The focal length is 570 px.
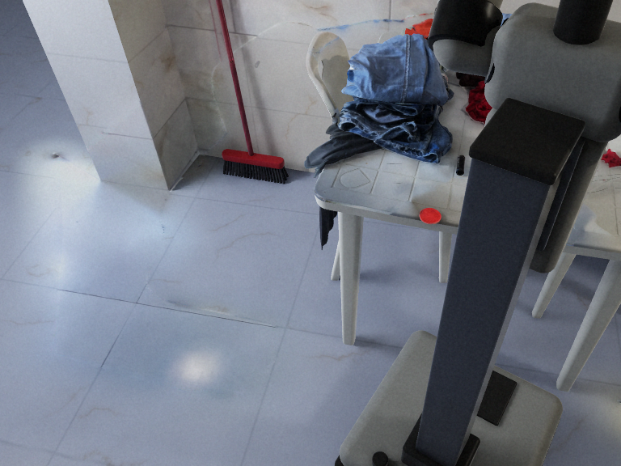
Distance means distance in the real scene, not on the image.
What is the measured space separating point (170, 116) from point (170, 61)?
0.216 metres

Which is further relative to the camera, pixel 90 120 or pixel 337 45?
pixel 90 120

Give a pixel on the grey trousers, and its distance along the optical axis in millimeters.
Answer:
(337, 145), 1466 millimeters

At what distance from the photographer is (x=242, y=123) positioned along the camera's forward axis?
233.7 centimetres

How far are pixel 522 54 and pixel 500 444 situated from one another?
109.7 centimetres

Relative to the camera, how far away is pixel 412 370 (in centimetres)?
162.3

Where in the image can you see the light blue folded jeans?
(392, 73)

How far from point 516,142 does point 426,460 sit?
0.948 metres

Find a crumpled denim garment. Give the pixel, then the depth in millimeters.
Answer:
[414,137], 1439 millimeters

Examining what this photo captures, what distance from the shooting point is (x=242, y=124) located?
2343mm

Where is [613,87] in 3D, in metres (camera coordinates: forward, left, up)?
(0.689, -0.378, 0.181)

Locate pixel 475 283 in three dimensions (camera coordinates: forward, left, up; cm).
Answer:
(85.9, -25.3, -7.8)

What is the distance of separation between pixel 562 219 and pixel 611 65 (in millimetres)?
257

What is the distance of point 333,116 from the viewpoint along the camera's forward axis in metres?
1.572

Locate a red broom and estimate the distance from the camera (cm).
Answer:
(248,158), 243.7 cm

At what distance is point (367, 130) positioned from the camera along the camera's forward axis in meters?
1.474

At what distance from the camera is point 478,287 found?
86.0 cm

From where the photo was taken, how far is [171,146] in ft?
7.932

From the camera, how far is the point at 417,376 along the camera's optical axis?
1.610 meters

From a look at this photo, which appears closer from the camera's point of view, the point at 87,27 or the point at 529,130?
the point at 529,130

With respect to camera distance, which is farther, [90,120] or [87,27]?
[90,120]
